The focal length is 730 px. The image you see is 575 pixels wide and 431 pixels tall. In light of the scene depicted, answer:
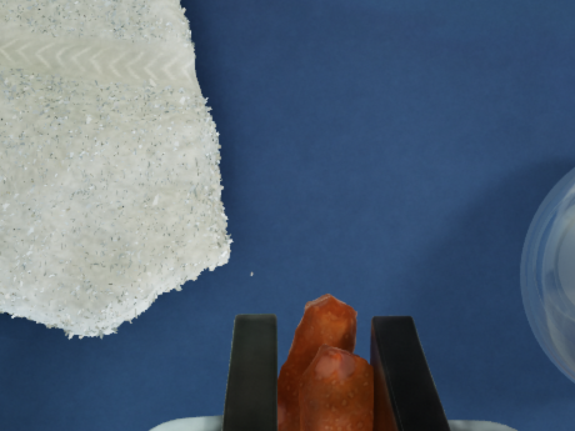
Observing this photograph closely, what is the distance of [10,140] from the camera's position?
212 millimetres

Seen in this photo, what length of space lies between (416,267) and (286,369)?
0.16 meters

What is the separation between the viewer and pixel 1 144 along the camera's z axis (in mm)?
212

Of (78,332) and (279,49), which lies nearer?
(78,332)

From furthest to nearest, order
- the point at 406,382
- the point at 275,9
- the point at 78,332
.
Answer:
the point at 275,9 → the point at 78,332 → the point at 406,382

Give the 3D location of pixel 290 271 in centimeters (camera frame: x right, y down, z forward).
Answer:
(0.1, 2.1, 27.3)

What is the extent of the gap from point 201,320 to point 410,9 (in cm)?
14.0

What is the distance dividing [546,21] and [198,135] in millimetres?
144

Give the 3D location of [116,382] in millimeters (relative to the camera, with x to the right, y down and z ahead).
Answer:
(-63, 62, 269)

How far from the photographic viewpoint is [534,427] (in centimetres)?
28.9

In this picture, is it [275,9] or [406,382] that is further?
[275,9]

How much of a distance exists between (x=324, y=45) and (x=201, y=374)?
0.429ft

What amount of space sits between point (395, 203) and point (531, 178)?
0.06 metres

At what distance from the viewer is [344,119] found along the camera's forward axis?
27.1 cm

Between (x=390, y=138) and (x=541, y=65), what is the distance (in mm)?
65

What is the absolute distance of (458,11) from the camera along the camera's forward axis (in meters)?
0.27

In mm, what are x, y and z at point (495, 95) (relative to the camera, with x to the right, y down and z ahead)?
(79, -46, 277)

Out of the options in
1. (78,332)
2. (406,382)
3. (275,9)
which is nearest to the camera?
(406,382)

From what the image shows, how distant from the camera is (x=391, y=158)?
0.27m

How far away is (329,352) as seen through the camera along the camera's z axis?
11.8cm

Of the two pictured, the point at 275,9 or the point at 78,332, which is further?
the point at 275,9

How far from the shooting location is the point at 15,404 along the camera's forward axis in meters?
0.27

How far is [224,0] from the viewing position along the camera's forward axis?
0.864ft
